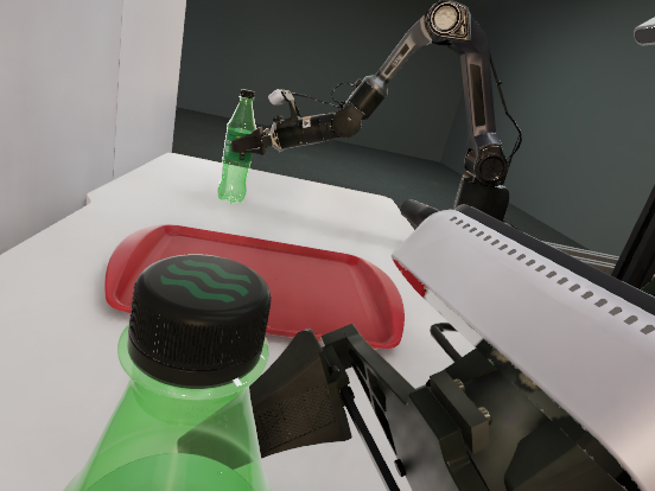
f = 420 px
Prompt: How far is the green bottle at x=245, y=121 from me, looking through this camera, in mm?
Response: 832 mm.

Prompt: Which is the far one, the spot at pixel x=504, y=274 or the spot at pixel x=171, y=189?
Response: The spot at pixel x=171, y=189.

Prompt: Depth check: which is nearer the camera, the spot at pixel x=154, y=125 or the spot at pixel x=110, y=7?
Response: The spot at pixel x=110, y=7.

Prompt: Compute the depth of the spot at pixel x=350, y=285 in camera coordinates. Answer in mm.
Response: 656 mm.

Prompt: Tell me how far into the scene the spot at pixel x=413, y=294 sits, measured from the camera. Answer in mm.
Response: 688 mm.

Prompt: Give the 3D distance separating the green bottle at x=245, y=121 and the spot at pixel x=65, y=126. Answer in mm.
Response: 326 mm.

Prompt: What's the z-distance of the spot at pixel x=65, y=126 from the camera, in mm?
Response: 639 mm.

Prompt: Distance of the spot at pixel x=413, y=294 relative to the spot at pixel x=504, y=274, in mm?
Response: 595 mm.

